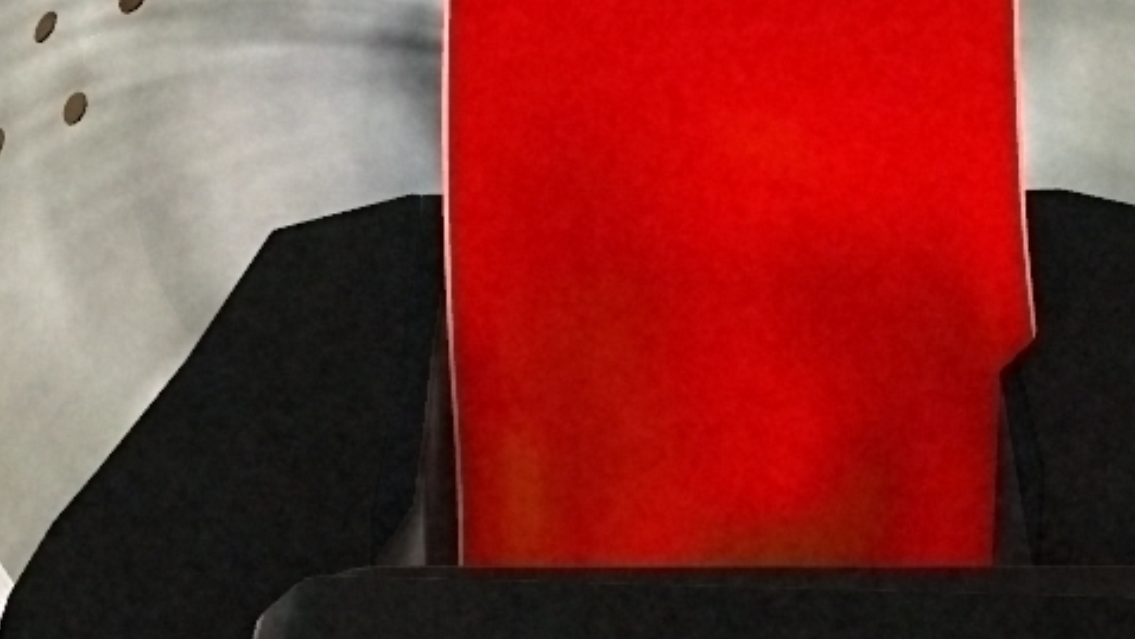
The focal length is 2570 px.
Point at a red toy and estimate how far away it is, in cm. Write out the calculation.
Location: (808, 312)
Endpoints: (442, 166), (1022, 166)
Apparent span = 1022 - 442 = 580 px
True span ≈ 2.7 cm
Depth = focal length × true span / apparent span = 2570 × 2.7 / 580 = 12.0 cm
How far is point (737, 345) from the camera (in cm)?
11.9
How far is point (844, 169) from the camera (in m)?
0.119
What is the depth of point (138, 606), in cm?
10.0
